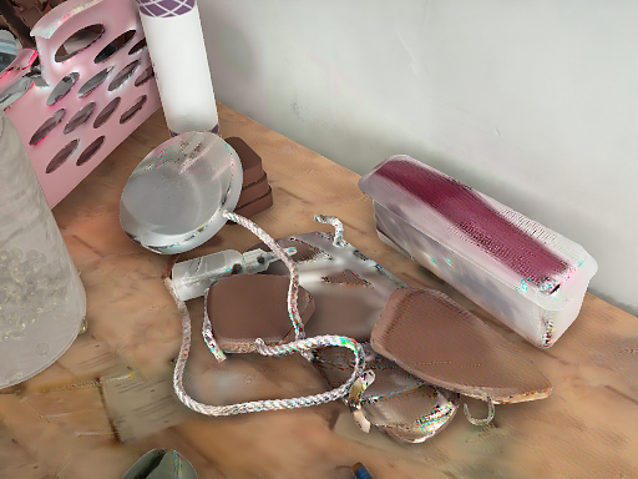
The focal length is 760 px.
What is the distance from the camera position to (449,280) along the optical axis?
566mm

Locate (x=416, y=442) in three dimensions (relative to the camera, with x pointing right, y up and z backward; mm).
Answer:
(62, -128, -480)

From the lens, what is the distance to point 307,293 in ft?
1.76

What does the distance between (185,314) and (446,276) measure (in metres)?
0.20

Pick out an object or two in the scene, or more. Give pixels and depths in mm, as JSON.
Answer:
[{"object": "brown pointed slab", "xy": [403, 333], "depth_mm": 518}, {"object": "pink plastic basket", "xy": [54, 28], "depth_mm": 551}, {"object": "small translucent bottle", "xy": [199, 280], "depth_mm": 561}, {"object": "grey round lid", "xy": [163, 202], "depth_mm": 608}, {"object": "white twisted rope", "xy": [181, 394], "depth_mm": 501}]

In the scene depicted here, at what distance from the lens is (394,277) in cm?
57.4

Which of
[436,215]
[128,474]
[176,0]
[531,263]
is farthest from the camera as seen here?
[176,0]

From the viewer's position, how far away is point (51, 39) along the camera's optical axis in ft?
1.88

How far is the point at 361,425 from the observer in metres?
0.48

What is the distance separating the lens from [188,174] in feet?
2.00

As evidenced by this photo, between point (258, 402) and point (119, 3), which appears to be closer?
point (258, 402)

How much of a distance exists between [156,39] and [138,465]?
1.093 ft

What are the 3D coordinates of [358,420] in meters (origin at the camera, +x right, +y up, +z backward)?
(0.025, -0.114, -0.477)

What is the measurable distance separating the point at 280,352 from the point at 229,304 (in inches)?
2.56

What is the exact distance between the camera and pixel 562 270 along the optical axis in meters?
0.49

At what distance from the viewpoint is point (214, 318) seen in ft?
1.75

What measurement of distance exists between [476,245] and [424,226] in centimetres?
4.1

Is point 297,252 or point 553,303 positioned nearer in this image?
point 553,303
